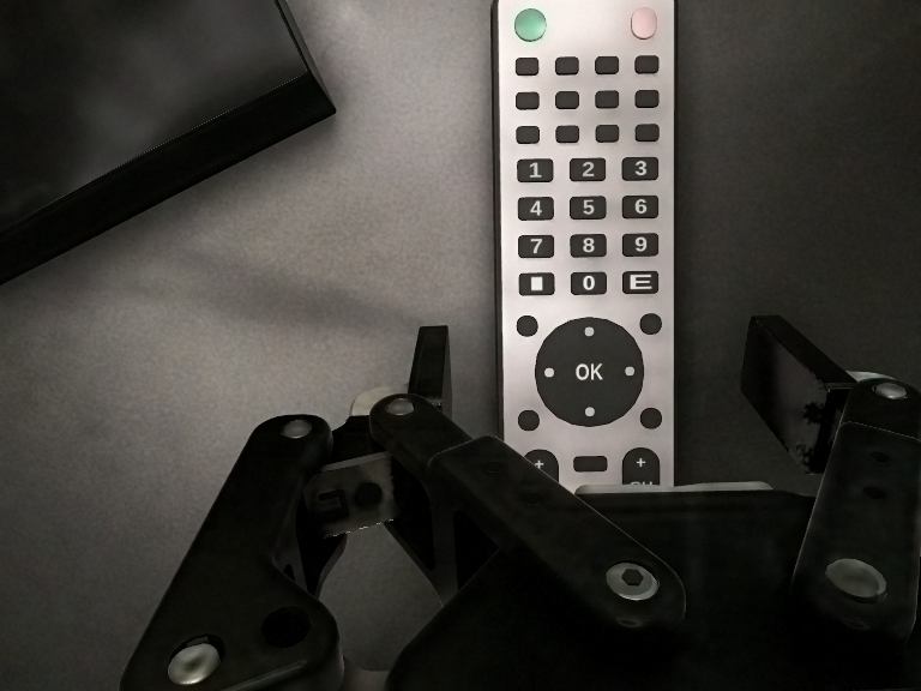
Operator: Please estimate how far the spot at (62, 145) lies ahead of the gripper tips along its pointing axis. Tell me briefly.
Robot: Estimated 1.2 centimeters.
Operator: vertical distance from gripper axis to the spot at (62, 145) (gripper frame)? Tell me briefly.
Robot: Target offset 4.8 centimeters up.
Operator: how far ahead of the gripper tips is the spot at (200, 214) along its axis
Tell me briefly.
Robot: About 3.5 centimeters along the axis.
